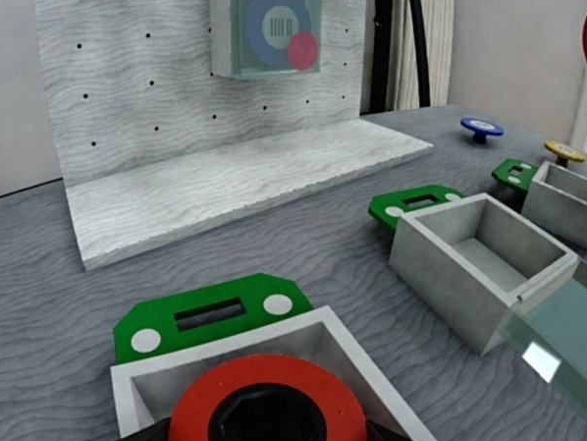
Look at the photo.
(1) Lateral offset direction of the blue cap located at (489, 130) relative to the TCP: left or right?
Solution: right
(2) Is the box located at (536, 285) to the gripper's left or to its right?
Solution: right
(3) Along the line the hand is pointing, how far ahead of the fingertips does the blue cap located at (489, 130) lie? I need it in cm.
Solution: 26.9
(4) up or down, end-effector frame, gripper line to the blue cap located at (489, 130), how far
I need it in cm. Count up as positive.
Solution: +18.1
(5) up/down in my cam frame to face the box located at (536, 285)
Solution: up
